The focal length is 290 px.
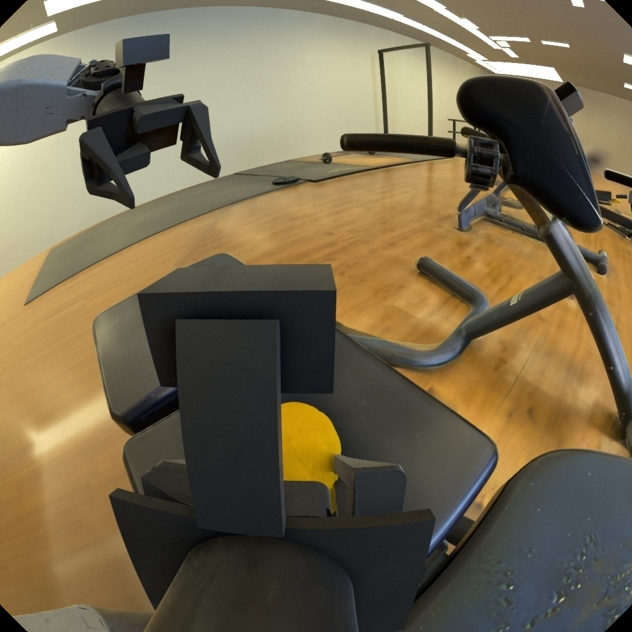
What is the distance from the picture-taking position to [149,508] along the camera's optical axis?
0.066m

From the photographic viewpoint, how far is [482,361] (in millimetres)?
802

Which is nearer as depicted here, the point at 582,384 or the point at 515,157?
the point at 515,157

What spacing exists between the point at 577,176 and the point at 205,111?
0.612 meters

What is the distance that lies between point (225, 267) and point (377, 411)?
0.178 m

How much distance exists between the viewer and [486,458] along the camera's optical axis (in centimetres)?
17.2

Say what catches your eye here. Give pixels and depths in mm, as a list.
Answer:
- dark grey ribbed cylinder [488,157]: 375 mm

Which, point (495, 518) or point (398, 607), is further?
point (495, 518)

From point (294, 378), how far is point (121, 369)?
0.283m

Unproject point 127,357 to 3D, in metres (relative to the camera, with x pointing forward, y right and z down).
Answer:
(0.272, -0.204, 0.045)

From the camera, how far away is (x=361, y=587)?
0.065 metres

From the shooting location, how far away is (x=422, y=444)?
18.7 centimetres

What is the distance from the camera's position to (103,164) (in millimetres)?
166

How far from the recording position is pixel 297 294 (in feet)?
0.181

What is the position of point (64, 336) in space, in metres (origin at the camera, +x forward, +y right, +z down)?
(1.128, -1.294, 0.106)

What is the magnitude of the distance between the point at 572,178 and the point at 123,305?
77.0 centimetres

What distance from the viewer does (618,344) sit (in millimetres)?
446

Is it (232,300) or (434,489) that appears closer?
(232,300)
